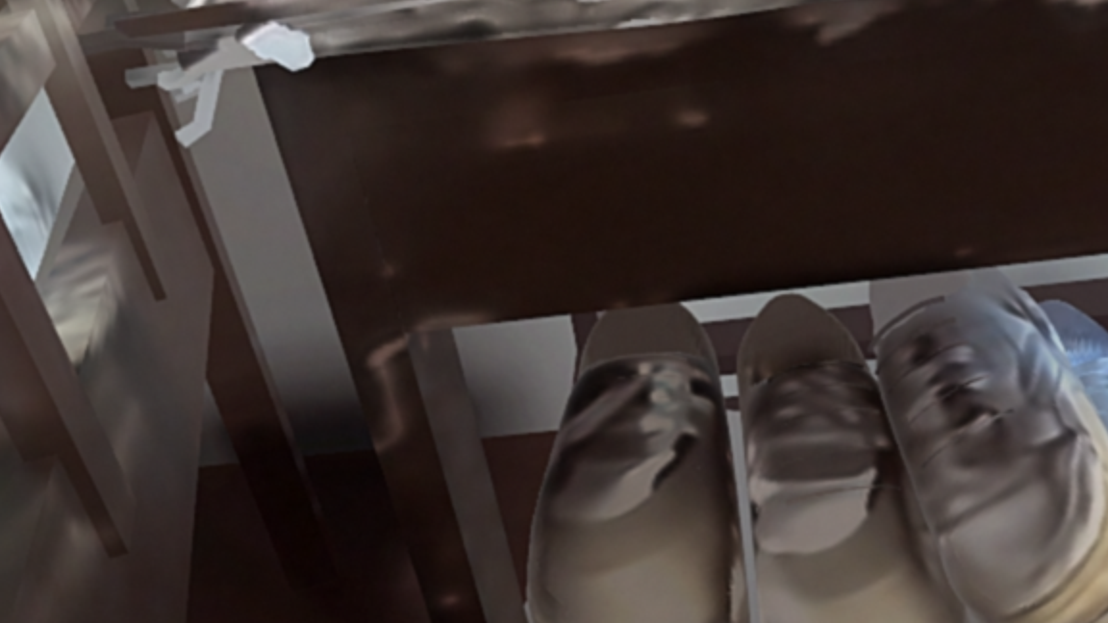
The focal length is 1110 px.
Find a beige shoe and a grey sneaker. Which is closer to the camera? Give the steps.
Beige shoe: pixel (629, 508), depth: about 52.7 cm
Grey sneaker: pixel (997, 439), depth: about 47.1 cm
Depths: 47.1 < 52.7
Closer: grey sneaker
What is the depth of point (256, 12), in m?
0.242
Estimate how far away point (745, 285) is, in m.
0.299
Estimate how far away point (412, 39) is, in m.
0.247
